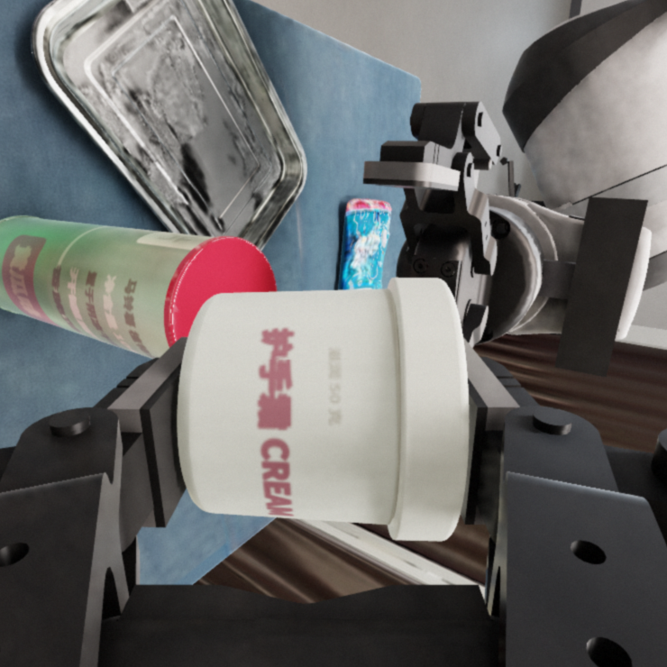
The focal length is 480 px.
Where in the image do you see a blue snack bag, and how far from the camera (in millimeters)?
(372, 237), 648 millimeters

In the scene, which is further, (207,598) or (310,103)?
(310,103)

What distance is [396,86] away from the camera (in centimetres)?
69.4

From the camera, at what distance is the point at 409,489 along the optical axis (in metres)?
0.08

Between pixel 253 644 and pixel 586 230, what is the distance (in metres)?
0.26

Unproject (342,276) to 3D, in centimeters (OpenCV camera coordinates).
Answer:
(1.2, -7.8, 64.7)

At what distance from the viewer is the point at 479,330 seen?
220 mm

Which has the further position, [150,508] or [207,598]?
[150,508]

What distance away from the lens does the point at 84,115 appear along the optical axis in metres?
0.33

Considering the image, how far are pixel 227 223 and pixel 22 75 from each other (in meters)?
0.20

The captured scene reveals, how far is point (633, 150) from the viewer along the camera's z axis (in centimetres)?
28.7

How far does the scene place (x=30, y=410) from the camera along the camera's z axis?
0.35 m

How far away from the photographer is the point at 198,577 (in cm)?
53.6

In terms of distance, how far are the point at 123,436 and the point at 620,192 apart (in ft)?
1.05

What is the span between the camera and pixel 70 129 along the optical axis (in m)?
0.34

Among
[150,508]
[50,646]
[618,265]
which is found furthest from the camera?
[618,265]

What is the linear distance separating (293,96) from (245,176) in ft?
0.38

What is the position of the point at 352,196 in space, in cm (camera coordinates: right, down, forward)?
(2.7, -18.8, 65.3)

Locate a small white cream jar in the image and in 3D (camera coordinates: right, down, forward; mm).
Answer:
(262, 372), at (-12, 7, 81)
